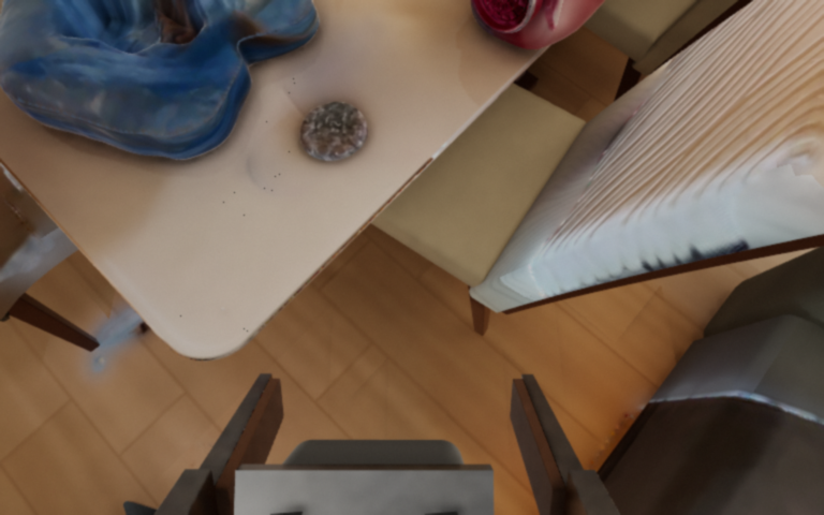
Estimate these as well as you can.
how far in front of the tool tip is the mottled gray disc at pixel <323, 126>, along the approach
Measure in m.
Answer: 0.348m
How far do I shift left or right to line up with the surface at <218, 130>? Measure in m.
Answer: left by 0.176m
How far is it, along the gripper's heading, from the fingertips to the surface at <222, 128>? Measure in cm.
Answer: 33.2cm
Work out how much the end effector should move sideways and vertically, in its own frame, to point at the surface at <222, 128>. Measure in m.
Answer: left by 0.173m, then up by 0.065m
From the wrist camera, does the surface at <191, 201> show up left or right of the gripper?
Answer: left
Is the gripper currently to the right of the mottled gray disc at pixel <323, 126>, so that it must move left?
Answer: yes
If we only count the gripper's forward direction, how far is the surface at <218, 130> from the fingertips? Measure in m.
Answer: 0.329m
